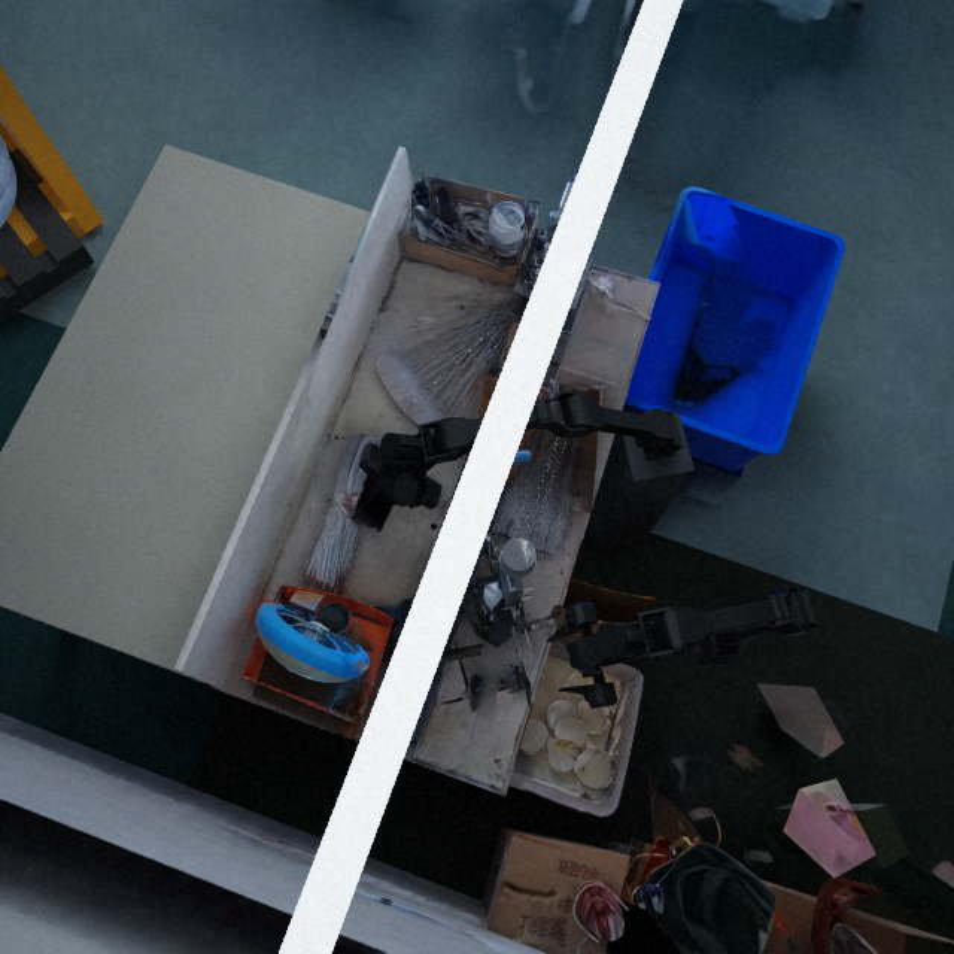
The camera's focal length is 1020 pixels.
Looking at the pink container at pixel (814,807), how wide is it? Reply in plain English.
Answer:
Approximately 0.13 m.
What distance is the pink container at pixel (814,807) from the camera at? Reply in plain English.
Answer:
Close to 2.11 m.
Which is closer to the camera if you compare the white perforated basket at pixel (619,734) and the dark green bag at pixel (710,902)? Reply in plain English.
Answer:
The dark green bag is closest.
